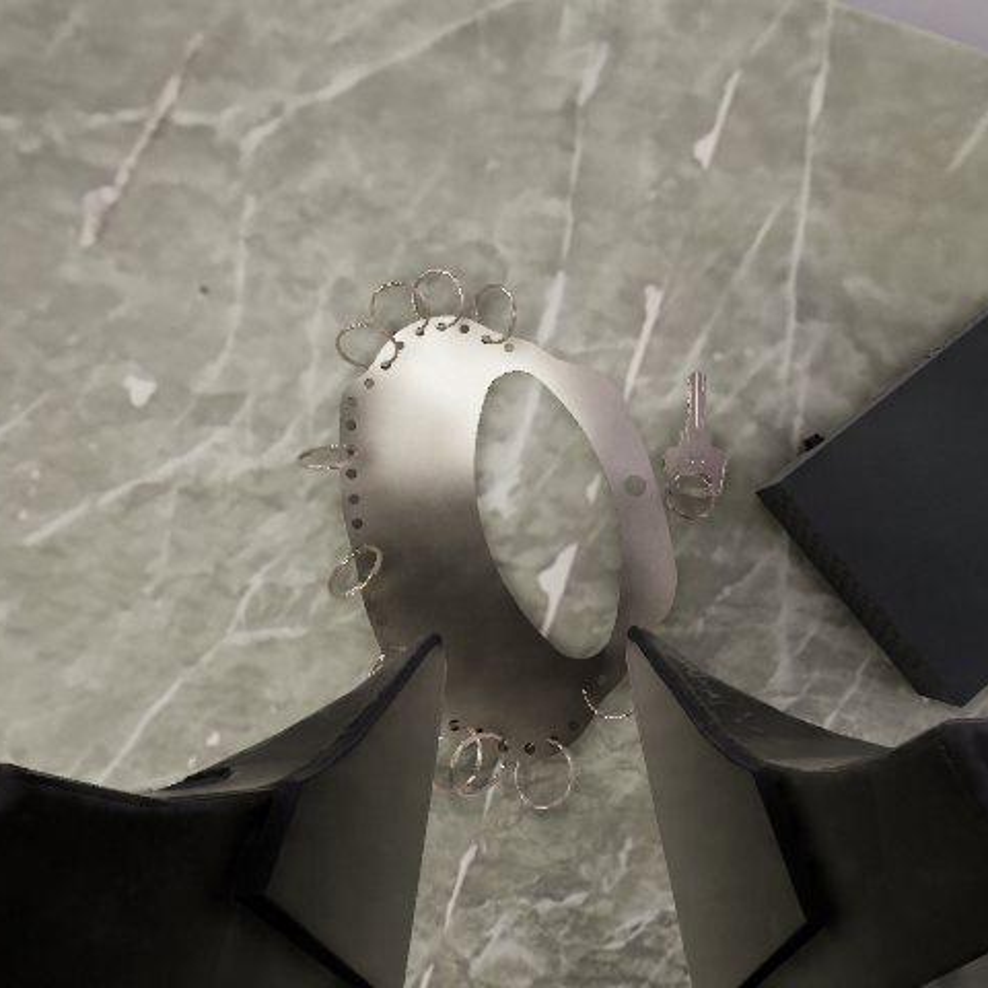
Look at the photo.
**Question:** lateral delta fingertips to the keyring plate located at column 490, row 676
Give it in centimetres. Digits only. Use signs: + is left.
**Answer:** +1.8

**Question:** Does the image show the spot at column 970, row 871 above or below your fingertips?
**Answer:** below

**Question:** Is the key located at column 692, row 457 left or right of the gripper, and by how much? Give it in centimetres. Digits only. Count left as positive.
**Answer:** -6.3

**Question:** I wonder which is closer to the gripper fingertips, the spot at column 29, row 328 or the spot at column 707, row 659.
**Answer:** spot at column 707, row 659

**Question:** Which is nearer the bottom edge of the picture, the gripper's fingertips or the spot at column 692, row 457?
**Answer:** the gripper's fingertips

